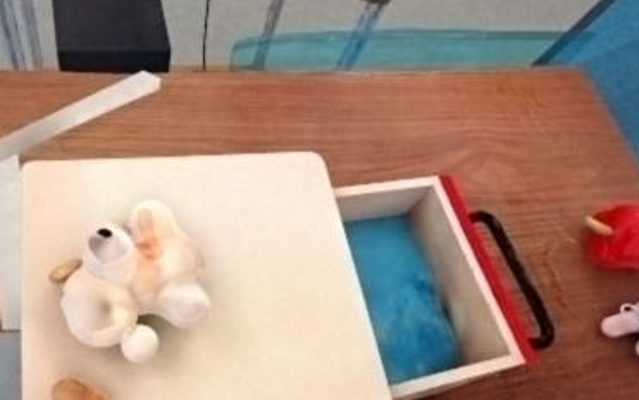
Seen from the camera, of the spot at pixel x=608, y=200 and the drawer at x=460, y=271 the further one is the spot at pixel x=608, y=200.
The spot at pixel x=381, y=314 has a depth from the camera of 31 cm.
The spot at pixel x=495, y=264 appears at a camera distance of 42 cm.
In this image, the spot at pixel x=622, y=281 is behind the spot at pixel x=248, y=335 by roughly 23 cm.
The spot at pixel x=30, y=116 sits 35 cm from the camera.
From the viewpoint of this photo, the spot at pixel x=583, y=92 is 57 cm away.
